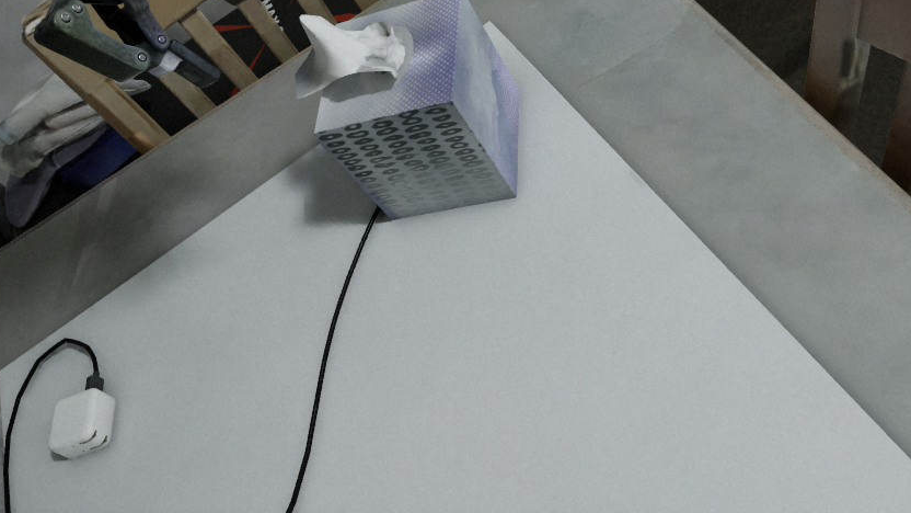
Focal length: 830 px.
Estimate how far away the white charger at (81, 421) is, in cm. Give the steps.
Real span ≈ 5.5 cm
Endpoints: (76, 457), (87, 389)
Span in the image = √((87 - 76)² + (457 - 389)²) = 69 px
Distance from the camera = focal length · real span / span in the image = 830 · 5.5 / 69 = 66.2 cm
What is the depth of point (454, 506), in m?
0.543
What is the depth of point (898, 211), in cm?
53.6
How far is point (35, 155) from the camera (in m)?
1.421
